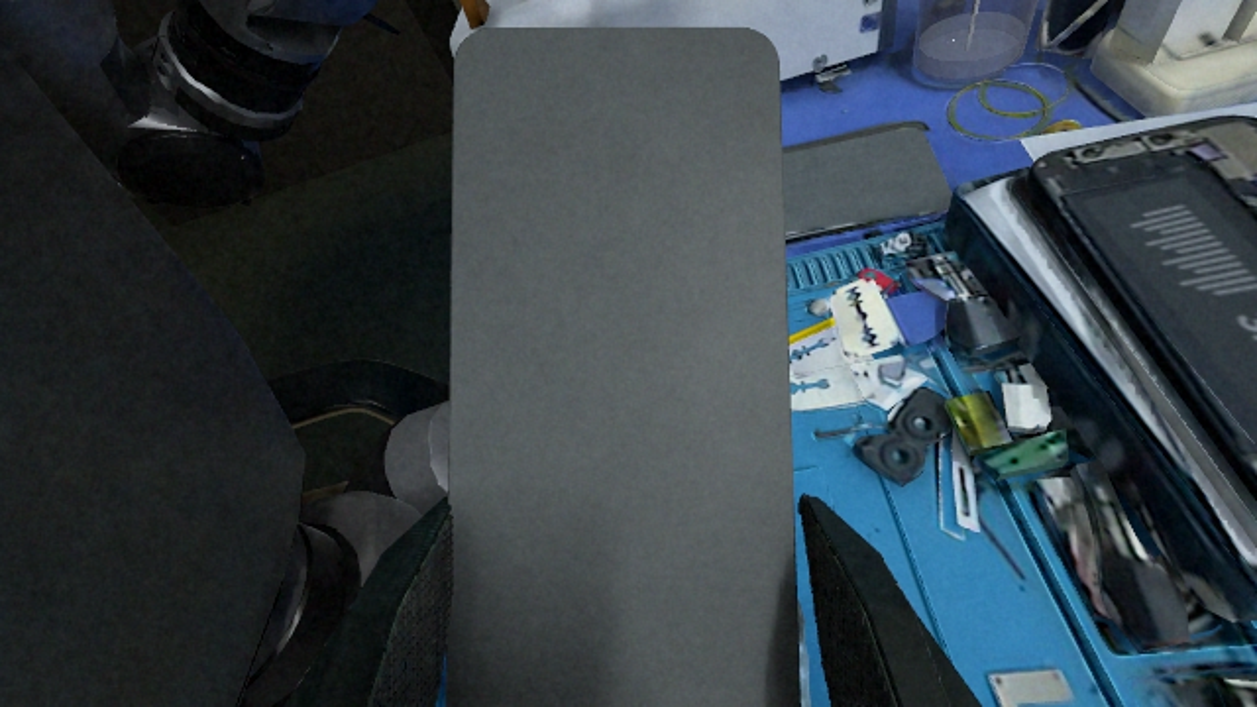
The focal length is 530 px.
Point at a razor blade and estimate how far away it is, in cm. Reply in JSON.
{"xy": [855, 315], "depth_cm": 23.7}
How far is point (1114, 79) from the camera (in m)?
0.272
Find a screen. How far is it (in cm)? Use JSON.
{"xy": [560, 187], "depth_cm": 11.1}
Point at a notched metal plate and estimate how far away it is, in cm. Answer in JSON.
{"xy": [1043, 686], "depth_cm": 15.3}
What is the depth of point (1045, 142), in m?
0.219
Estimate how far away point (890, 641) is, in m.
0.077
